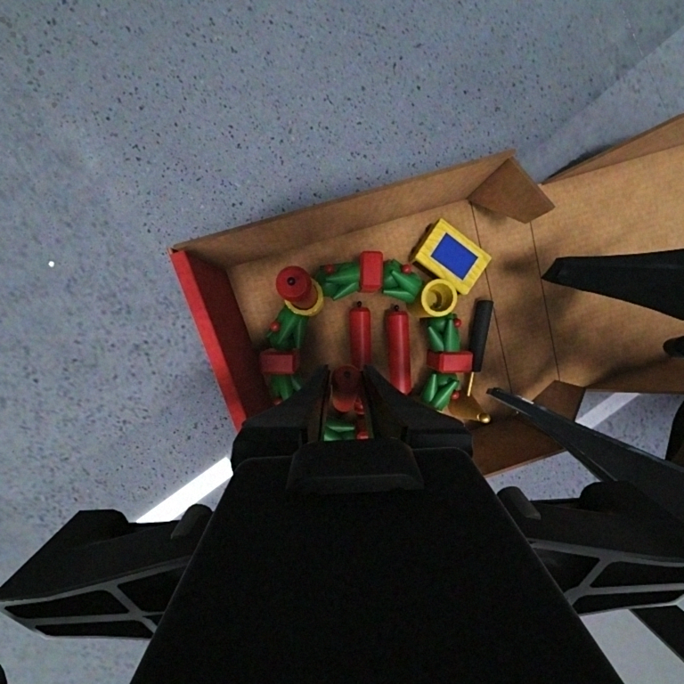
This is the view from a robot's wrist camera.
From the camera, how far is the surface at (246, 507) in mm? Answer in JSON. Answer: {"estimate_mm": 27}
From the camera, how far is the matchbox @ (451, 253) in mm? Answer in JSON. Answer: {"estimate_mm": 142}
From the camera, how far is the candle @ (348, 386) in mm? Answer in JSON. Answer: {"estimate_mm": 99}
